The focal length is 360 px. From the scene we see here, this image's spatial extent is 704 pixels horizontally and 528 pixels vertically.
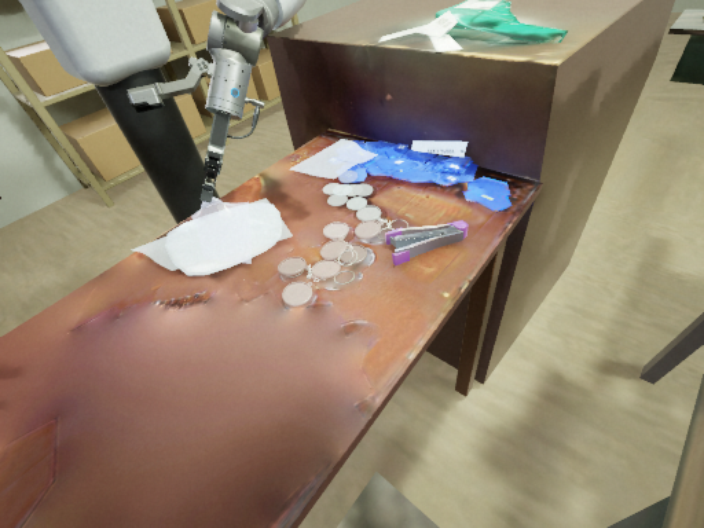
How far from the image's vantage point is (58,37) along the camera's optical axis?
23.37 inches

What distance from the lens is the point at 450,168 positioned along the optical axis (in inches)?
25.47

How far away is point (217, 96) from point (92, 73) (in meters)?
0.27

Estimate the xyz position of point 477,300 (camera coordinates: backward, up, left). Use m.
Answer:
(-0.794, -0.081, -0.279)

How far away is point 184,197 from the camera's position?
864mm

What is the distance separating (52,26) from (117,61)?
0.301 feet

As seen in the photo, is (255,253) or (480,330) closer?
(255,253)

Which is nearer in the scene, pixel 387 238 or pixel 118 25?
pixel 387 238

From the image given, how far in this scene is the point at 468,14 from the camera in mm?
611

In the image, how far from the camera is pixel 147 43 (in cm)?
66.6

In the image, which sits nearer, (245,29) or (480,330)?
(245,29)

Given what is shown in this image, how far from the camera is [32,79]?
5.838 ft

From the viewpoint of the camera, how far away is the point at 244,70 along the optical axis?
56.8cm

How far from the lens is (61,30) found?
1.916ft

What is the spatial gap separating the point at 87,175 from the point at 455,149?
2.21 metres

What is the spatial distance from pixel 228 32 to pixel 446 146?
0.41m

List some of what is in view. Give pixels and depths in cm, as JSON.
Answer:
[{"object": "green cloth", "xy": [503, 21], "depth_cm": 56.5}, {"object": "white plastic bag", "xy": [167, 248], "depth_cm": 59.3}, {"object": "stapler", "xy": [447, 234], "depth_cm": 51.6}, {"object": "thin whitish sheet", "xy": [224, 237], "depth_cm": 58.3}, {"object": "white cards", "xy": [442, 21], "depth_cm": 63.5}]

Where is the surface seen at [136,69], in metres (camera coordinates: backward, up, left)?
(-0.677, 0.368, 0.407)
